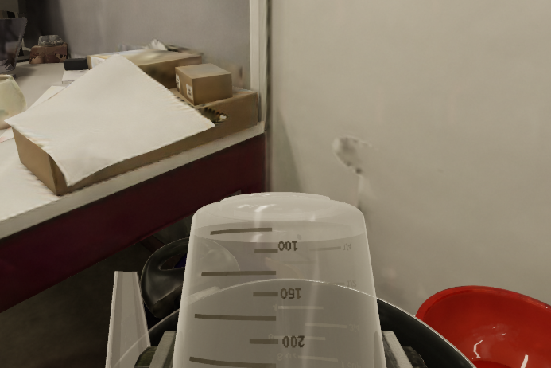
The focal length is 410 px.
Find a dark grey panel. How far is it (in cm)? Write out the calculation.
Pixel: (1, 44)
Edge pixels: (1, 73), (5, 18)
Size in the image = √((5 − 1)² + (73 − 18)²) = 55 px
True size ≈ 17.7 cm
Distance from the camera = focal length × true size / size in the image = 410 × 17.7 / 55 = 131.9 cm
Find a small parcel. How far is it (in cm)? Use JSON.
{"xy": [211, 77], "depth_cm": 82.7}
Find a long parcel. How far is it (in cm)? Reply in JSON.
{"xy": [91, 133], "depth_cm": 65.0}
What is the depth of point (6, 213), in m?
0.602
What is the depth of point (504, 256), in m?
0.719
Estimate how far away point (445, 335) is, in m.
0.381
